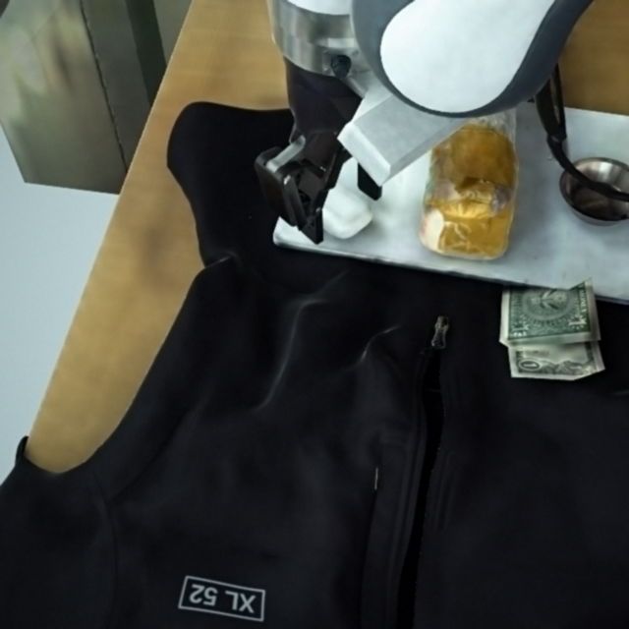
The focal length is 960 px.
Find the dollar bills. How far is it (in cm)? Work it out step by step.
Position in the image: (539, 345)
Edges: (500, 335), (599, 327)
Apparent size = sqrt((599 - 500)^2 + (335 - 327)^2) = 99 px
Actual size ≈ 7.0 cm
Depth = focal length * actual size / apparent size = 960 * 7.0 / 99 = 67.9 cm
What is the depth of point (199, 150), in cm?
77.6
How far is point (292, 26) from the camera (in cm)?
56.7
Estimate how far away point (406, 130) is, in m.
0.561
